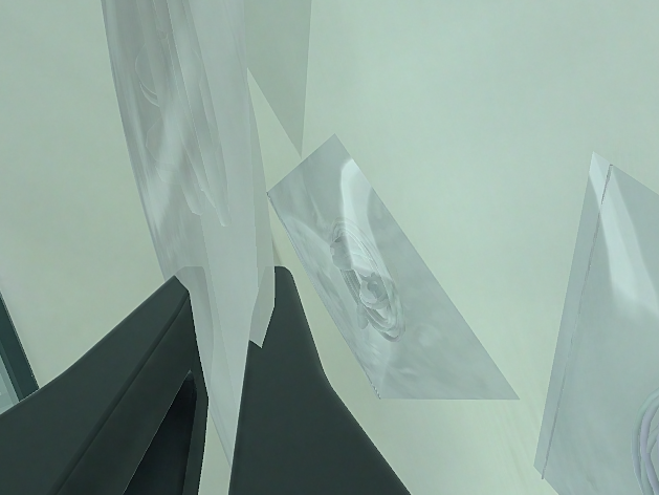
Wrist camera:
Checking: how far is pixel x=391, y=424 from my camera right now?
12.7 in
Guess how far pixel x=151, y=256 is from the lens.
13.8 in
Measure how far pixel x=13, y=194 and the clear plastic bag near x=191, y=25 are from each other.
11.6 in
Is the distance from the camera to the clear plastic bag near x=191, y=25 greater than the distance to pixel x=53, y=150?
no
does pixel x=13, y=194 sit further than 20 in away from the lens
no
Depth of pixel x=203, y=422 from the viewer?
3.9 in
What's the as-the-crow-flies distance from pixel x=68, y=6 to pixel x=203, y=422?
11.7 in
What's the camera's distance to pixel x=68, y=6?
13.5 in
